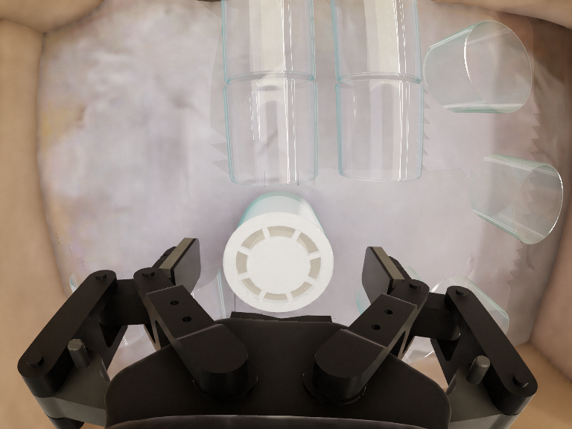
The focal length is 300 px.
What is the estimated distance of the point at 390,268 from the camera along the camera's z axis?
11.9cm

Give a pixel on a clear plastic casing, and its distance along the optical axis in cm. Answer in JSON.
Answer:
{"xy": [440, 65], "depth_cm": 14.8}

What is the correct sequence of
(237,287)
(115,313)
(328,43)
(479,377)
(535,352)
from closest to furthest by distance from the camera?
1. (479,377)
2. (115,313)
3. (237,287)
4. (328,43)
5. (535,352)

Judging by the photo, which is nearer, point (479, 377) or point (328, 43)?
point (479, 377)

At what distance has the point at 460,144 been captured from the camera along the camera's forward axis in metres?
0.190

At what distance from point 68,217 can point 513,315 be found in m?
0.420

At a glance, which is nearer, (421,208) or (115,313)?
(115,313)

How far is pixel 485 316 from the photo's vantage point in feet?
0.265

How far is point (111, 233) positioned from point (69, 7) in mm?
166

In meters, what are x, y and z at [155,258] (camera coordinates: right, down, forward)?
(-0.094, 0.031, 0.198)

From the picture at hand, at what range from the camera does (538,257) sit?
0.219 meters

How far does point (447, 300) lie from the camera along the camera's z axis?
97 mm

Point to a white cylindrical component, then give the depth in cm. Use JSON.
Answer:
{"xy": [287, 254], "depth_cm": 14.8}

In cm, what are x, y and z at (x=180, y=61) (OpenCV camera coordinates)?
(-6.6, -9.6, 16.0)

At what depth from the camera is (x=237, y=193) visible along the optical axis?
193mm

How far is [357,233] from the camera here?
8.15 inches

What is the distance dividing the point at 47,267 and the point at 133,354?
0.115m

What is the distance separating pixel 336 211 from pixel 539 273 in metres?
0.239

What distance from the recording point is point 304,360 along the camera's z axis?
2.68 inches
